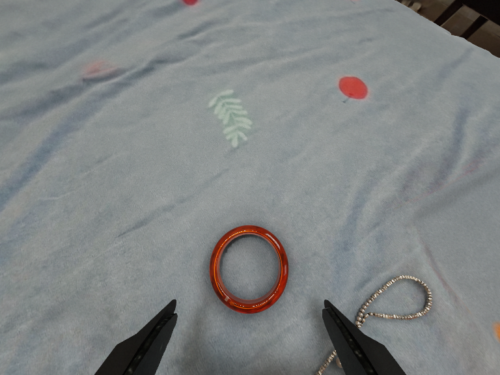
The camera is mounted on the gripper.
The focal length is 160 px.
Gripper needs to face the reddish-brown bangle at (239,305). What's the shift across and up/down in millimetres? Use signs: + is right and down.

(-9, 28)

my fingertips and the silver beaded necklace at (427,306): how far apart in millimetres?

172

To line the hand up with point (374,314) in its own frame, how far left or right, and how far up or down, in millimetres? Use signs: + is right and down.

(115, 45)

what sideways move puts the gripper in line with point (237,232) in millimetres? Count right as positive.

-12

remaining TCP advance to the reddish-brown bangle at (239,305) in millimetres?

16

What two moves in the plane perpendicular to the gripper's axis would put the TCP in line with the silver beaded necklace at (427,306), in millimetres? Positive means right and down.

(165, 38)

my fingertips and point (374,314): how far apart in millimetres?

126

